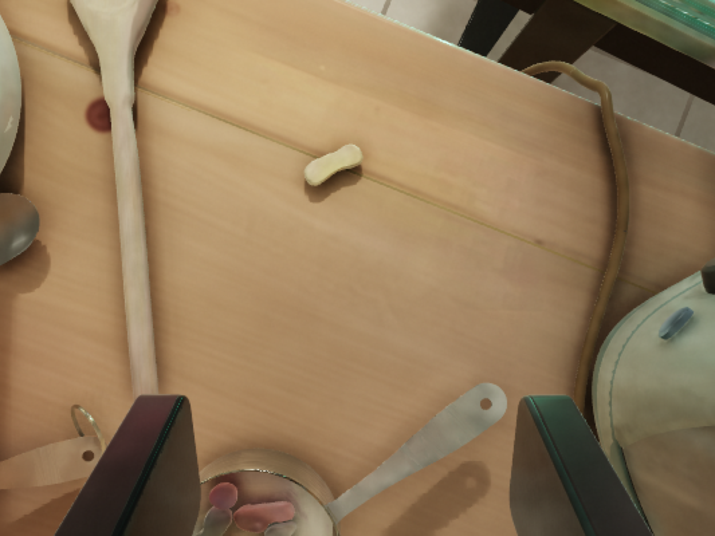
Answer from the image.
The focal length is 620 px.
Q: Estimate the camera's range to the wooden spoon seen at (114, 48). Report lengths in m. No need to be exact. Digits only.
A: 0.31
Q: The silver spoon seen at (4, 237): less than 0.7 m from camera? Return a boolean.
A: True
Q: Need depth of the power cord seen at (609, 119) from the camera. Report lengths in m. No need to be exact. Digits only.
A: 0.32
Q: How far back from the lens is the sweet seen at (254, 513)? Report lengths in m. No need to be exact. Digits only.
A: 0.31
Q: For this image, determine the depth of the spot at pixel (148, 186). Report lengths in m. No need to be exact. Digits only.
A: 0.32
Q: Range to the measuring cup seen at (22, 472)? Report lengths in m. No need to be exact. Digits only.
A: 0.29
Q: Give the depth of the spot at pixel (228, 515) relative to the camera. Report lengths in m. No need to be exact. Digits only.
A: 0.31
